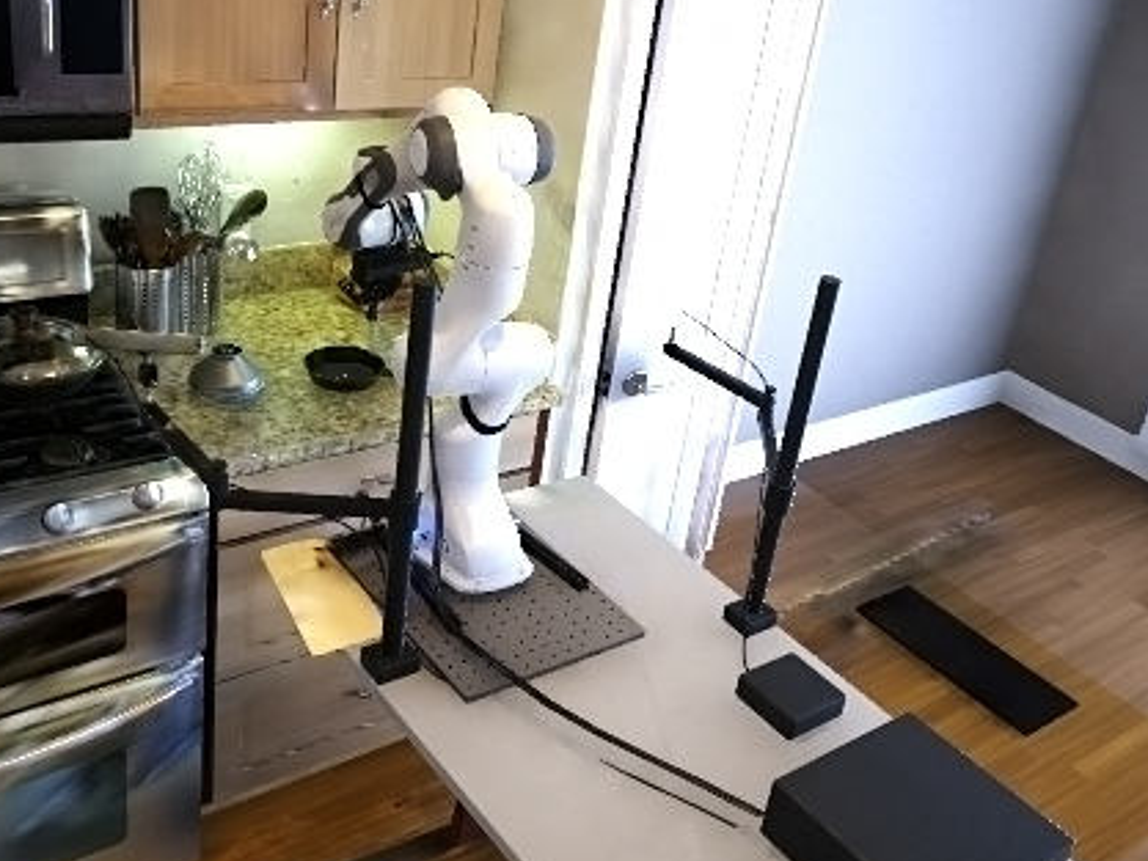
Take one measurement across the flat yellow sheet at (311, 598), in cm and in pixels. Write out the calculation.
True size ≈ 11.6 cm
Edges: (289, 609), (352, 578)
Size in pixels = √((352 − 289)² + (609 − 578)²) = 70 px
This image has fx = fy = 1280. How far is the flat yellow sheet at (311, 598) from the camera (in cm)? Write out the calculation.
Depth = focal length × true size / size in pixels = 1280 × 11.6 / 70 = 212.1 cm
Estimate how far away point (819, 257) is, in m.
4.045
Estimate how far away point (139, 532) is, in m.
2.059
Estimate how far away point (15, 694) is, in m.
2.045
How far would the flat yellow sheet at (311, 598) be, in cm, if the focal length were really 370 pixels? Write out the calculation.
Depth = focal length × true size / size in pixels = 370 × 11.6 / 70 = 61.3 cm
